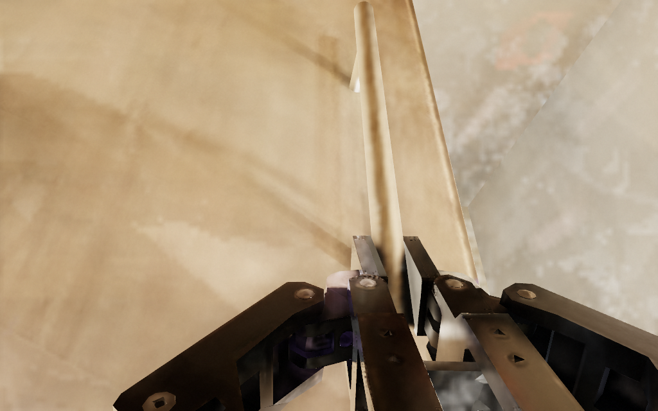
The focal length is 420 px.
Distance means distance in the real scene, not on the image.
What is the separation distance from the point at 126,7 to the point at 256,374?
10.79 inches

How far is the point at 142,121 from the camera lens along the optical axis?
22.0 cm

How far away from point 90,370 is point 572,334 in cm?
15.3

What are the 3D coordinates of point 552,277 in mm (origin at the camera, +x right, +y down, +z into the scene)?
(380, 123, 713)

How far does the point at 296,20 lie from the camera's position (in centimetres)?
29.8

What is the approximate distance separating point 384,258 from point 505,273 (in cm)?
78.8

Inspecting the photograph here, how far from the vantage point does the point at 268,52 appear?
0.271 m

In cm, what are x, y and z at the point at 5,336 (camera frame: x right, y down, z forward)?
(-11.5, 4.7, 15.0)

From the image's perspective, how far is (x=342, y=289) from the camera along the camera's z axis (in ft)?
0.424

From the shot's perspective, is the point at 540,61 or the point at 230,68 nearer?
the point at 230,68

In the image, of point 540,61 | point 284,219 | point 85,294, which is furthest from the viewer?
point 540,61

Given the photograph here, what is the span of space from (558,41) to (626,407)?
28.36 inches

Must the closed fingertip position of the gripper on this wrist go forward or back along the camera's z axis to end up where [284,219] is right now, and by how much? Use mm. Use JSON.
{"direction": "forward", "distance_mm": 28}

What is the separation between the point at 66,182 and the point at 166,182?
4.3 cm

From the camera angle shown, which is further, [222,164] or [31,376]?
[222,164]

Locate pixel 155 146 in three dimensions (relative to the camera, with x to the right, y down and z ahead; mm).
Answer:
(-87, -30, 211)

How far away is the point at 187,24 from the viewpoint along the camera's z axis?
277 mm

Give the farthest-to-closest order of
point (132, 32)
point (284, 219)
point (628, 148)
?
point (628, 148)
point (132, 32)
point (284, 219)

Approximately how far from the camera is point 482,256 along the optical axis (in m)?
0.948

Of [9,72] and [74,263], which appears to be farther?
[9,72]

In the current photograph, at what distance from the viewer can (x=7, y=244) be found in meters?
0.170

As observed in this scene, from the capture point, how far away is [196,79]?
0.805 feet

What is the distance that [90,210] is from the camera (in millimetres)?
185

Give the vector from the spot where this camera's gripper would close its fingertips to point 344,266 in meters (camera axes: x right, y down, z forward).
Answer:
(-0.015, 0.006, 0.017)

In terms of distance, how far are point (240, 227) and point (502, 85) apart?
695mm

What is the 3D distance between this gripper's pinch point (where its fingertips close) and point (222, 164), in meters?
0.095

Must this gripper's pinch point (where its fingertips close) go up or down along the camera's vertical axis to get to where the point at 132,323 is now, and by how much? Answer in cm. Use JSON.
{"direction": "down", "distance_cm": 2.3}
